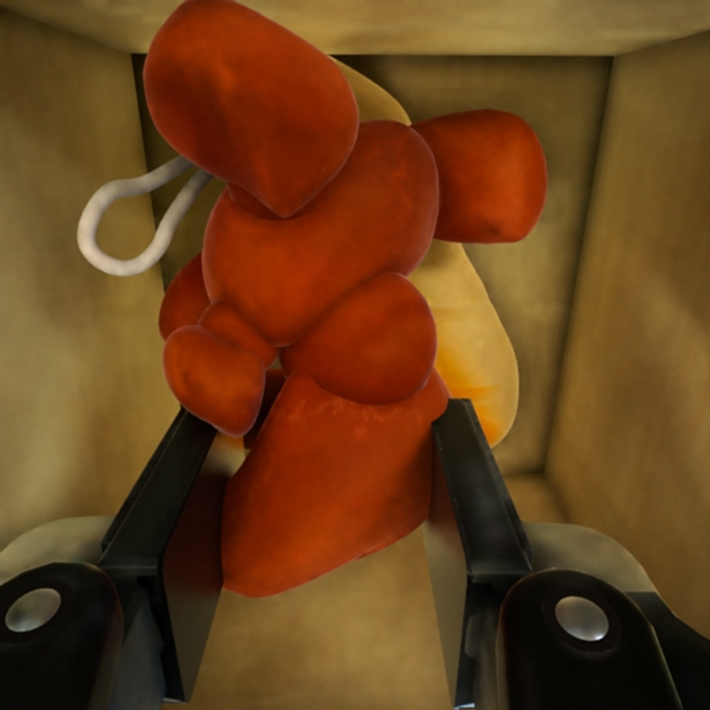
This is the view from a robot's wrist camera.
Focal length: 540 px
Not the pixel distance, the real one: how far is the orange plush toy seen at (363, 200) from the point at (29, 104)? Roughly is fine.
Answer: 5 cm
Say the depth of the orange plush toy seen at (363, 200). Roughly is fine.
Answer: 6 cm
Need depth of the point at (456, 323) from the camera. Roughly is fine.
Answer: 12 cm
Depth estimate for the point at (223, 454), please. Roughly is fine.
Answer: 8 cm
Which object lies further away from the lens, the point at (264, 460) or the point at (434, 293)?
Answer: the point at (434, 293)
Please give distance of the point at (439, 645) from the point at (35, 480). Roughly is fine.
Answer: 8 cm
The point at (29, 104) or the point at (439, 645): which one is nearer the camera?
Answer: the point at (29, 104)
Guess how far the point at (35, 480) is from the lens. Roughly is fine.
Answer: 8 cm
